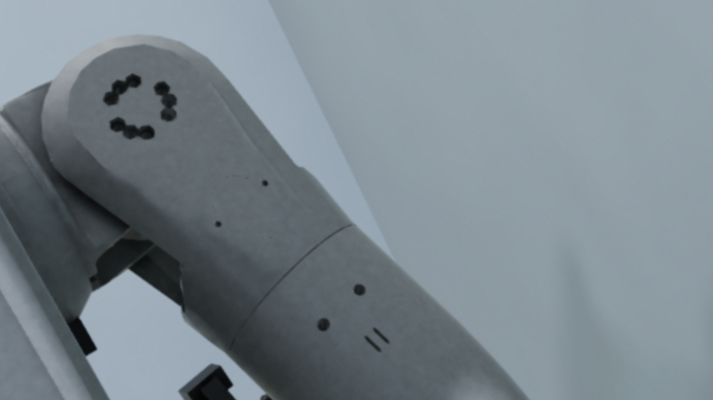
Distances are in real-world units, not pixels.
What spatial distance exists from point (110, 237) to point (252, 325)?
0.333 ft

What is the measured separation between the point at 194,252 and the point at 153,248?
10.1cm

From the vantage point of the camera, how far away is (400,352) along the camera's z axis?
2.675 ft

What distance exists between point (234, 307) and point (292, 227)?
58 millimetres

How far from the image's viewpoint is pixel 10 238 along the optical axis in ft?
2.105

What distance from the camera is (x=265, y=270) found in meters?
0.829

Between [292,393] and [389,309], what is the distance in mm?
76

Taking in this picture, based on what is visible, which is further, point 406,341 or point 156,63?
point 156,63

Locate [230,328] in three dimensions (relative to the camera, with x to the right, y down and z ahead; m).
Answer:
(-0.075, 0.077, 0.843)

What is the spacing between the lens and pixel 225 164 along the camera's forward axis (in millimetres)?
850

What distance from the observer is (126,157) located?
84.5 cm

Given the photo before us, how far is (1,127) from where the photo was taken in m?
0.846

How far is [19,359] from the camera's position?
0.649m

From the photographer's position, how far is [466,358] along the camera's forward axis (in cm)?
82.8

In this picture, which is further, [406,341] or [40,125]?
[40,125]

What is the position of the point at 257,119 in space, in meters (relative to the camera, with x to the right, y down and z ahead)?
(-0.062, -0.051, 0.879)

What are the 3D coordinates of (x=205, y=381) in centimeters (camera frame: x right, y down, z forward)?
(-14.3, 17.3, 134.4)

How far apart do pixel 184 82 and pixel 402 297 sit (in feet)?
0.621

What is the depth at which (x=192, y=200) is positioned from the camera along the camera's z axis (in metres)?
0.839

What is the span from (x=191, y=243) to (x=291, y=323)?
0.250 feet
